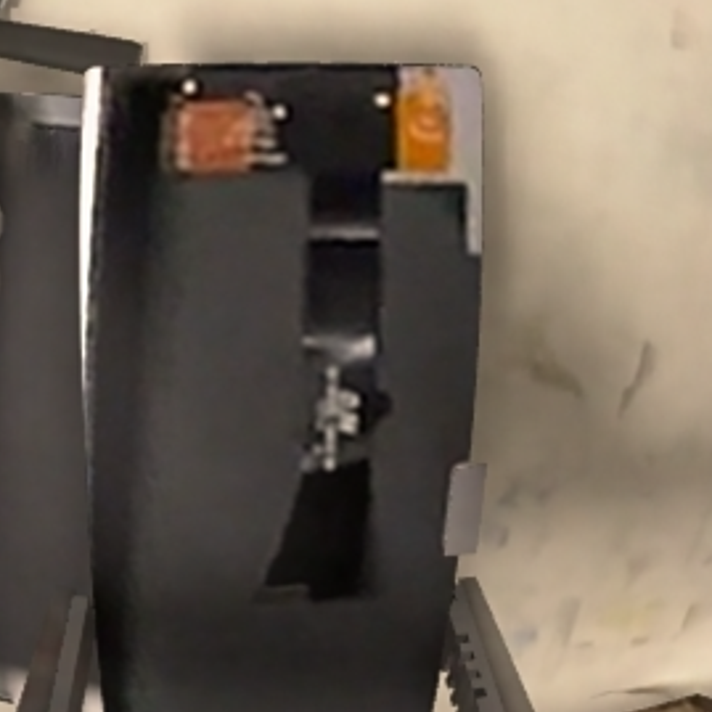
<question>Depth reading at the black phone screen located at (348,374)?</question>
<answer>114 mm</answer>
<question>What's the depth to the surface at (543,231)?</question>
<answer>157 mm</answer>
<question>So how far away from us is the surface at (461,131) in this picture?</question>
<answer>107 mm</answer>
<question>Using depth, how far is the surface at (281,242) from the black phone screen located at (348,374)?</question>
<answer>24 mm</answer>
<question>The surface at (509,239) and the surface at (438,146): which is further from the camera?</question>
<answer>The surface at (509,239)</answer>
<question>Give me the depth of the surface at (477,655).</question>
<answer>116 mm</answer>
